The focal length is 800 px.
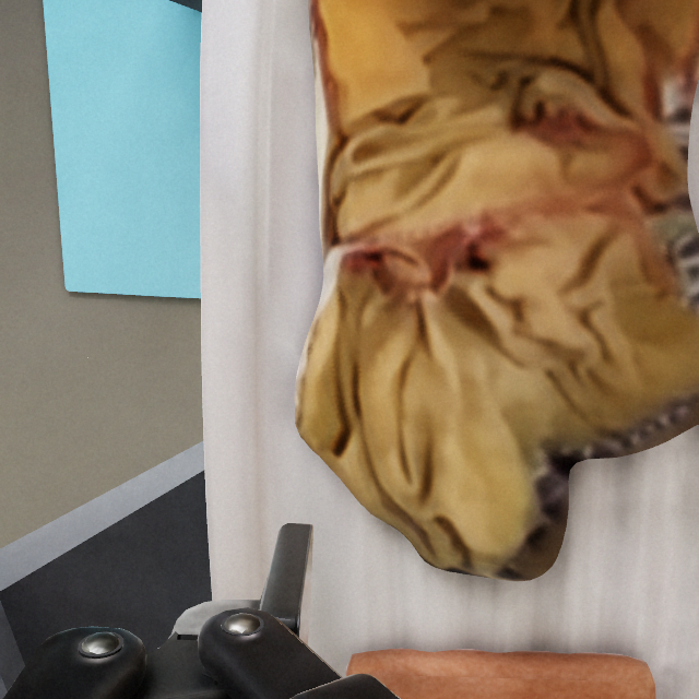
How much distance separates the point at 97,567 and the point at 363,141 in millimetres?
341

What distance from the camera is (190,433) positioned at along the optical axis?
3.935 ft

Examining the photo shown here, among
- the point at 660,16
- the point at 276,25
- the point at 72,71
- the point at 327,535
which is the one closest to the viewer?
the point at 660,16

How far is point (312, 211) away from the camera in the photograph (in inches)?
9.62

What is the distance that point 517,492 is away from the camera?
235 mm

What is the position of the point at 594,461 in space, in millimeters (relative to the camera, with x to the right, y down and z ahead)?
(79, 36, 258)

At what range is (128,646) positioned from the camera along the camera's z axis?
0.10 m

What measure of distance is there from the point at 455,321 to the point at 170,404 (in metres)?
1.03

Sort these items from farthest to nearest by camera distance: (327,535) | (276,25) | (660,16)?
(327,535) → (276,25) → (660,16)

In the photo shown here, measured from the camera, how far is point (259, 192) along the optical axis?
246mm

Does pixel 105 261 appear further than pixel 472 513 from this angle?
Yes

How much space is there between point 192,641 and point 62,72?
3.927 feet

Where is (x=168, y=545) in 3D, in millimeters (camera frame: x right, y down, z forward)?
(-119, 129, 525)

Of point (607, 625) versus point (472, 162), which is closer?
point (472, 162)

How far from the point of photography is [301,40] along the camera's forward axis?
235 millimetres

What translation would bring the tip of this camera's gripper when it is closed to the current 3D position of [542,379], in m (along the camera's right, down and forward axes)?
(0.023, -0.034, 0.063)

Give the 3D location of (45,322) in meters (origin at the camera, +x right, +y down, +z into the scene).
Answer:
(-0.482, -0.042, 1.265)

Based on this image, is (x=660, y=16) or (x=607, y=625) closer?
(x=660, y=16)

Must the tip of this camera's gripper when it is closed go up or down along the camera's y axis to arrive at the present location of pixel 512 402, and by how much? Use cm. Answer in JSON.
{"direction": "up", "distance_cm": 2.7}

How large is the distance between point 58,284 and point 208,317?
1.07 m

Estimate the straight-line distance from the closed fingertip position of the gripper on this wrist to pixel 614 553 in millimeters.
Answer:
118

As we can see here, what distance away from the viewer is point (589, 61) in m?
0.21

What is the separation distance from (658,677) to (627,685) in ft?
0.07

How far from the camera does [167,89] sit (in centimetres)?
109.7

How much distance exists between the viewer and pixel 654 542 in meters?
0.26

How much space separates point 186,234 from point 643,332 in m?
0.97

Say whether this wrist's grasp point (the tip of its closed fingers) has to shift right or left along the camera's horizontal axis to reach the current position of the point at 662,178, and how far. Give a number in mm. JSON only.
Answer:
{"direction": "right", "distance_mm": 52}
